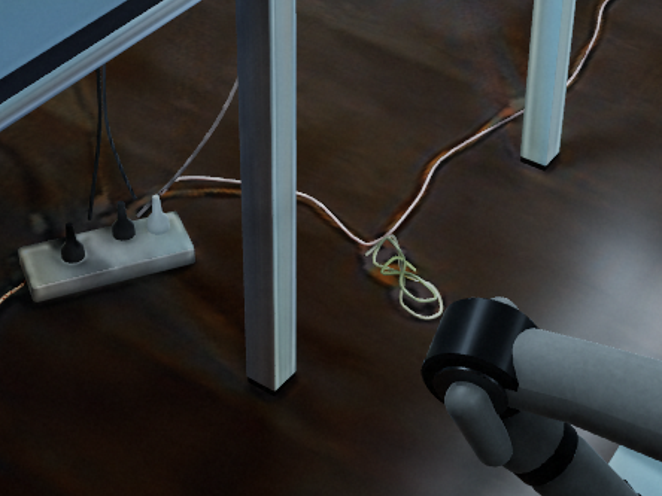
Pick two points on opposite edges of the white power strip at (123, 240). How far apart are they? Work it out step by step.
Actual size ~ 24.8 cm
Endpoints: (20, 266), (183, 225)
Size in the image = sqrt((183 - 20)**2 + (266 - 225)**2) = 168 px
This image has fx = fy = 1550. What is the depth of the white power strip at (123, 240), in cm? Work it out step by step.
Depth = focal length * actual size / size in the image = 1550 * 24.8 / 168 = 228.8 cm
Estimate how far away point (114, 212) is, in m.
2.450
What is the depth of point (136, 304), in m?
2.287
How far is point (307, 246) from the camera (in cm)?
240.6
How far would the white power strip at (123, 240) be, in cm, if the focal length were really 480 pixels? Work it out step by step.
Depth = focal length * actual size / size in the image = 480 * 24.8 / 168 = 70.9 cm
